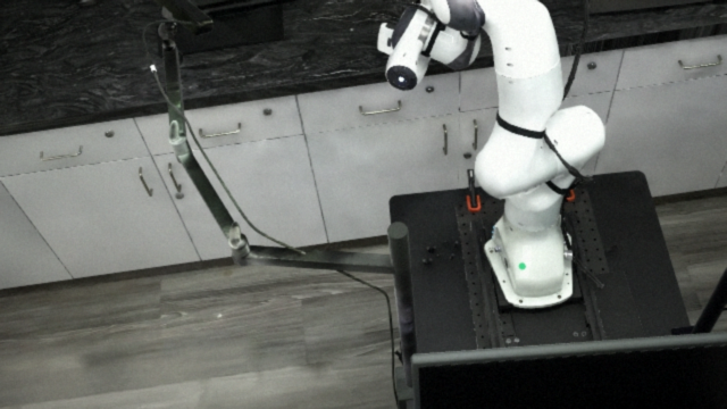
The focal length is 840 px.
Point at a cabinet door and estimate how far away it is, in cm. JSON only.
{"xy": [404, 153], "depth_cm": 234.4}
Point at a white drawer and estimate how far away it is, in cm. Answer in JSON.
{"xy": [356, 105], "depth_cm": 215.1}
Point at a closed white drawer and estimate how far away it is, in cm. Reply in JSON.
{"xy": [702, 51], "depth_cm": 213.7}
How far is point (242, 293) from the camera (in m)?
2.721
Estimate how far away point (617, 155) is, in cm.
246.5
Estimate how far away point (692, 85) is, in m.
2.243
